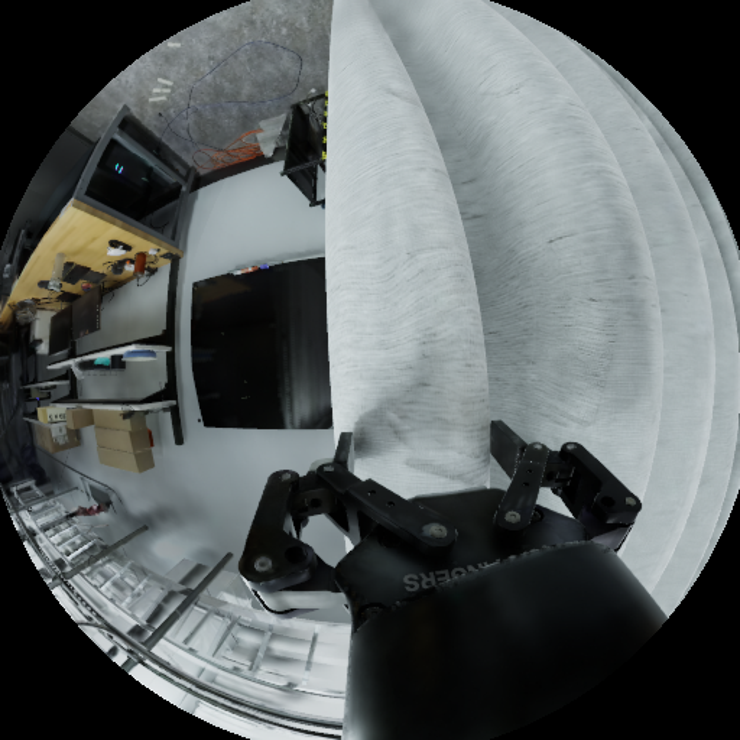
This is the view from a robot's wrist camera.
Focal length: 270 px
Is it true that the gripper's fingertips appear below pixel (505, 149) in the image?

Yes

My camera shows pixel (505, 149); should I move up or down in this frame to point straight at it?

Up

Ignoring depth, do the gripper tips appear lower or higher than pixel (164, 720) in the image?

Higher

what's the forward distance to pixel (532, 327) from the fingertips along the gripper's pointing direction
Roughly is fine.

2 centimeters

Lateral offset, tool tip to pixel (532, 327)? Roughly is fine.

9 centimeters right

